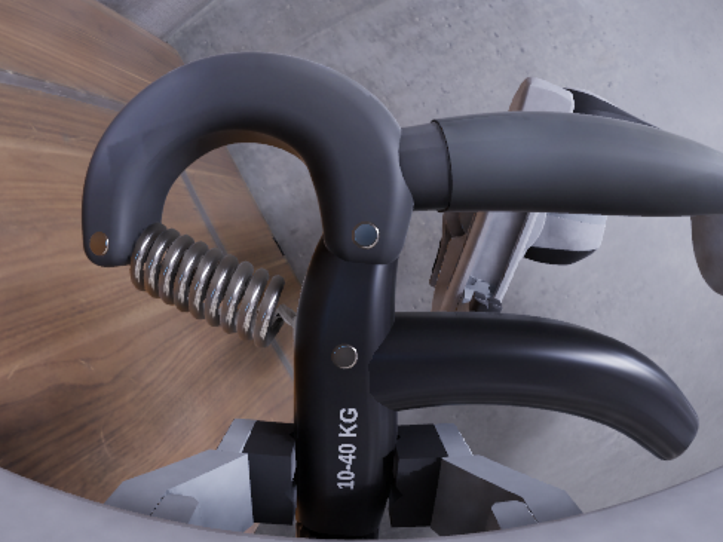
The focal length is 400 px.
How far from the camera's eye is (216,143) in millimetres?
76

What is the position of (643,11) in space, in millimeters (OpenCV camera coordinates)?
(629, -550, 601)

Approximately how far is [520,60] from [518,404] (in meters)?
0.772

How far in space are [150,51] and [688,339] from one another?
1230mm

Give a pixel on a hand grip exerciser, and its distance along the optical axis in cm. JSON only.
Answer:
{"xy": [358, 190], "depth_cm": 6.6}

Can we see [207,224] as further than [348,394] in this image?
Yes

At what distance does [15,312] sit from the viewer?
193mm

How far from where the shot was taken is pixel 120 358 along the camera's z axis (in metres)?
0.271

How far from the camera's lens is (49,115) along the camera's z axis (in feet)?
0.945

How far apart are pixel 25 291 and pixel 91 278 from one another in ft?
0.229

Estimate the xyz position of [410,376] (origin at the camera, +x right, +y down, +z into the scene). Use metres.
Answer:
(0.009, 0.019, 0.070)

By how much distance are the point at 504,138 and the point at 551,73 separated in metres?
0.765

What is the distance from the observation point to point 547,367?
69 mm

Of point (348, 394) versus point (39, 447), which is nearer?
point (348, 394)

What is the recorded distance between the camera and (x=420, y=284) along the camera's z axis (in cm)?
73.1

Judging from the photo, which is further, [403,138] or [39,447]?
[39,447]

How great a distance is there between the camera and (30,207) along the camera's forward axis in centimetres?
23.6

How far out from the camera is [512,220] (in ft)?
0.841
